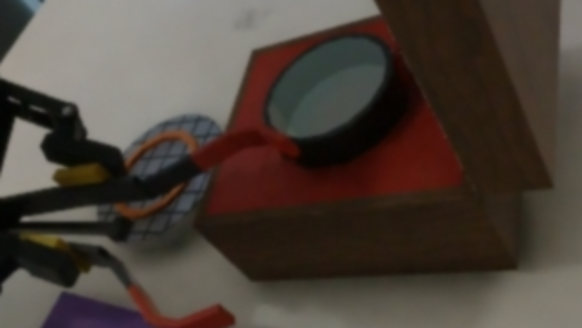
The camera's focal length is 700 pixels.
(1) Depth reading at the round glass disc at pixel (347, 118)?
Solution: about 9.8 in
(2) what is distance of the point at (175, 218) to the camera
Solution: about 13.3 in
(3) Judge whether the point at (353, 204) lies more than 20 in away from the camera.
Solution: no
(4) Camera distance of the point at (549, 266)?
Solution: about 9.6 in
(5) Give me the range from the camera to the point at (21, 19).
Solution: about 32.9 in
